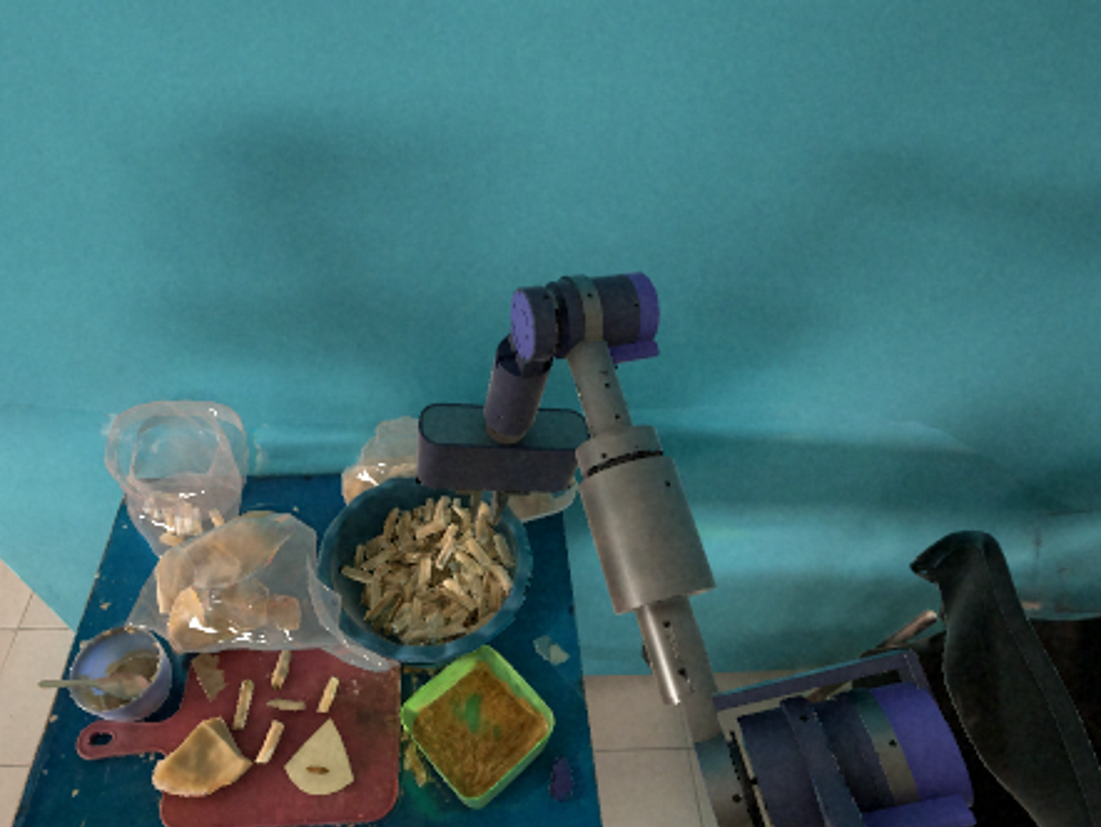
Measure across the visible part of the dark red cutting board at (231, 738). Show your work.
Real size ≈ 34.9 cm
Endpoints: (77, 748), (400, 729)
Size in the image = √((400 − 77)² + (748 − 729)²) = 324 px
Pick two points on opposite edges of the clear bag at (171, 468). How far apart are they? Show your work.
Real size ≈ 14.8 cm
Endpoints: (125, 492), (243, 433)
Size in the image = √((243 − 125)² + (492 − 433)²) = 132 px
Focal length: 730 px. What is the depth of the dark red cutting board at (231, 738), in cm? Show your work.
Depth = focal length × real size ÷ size in the image = 730 × 34.9 ÷ 324 = 78.6 cm
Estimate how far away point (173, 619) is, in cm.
82.6
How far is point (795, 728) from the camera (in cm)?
43.8
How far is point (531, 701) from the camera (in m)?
0.775
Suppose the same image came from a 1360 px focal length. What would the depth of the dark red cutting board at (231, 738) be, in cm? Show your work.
Depth = focal length × real size ÷ size in the image = 1360 × 34.9 ÷ 324 = 146.5 cm
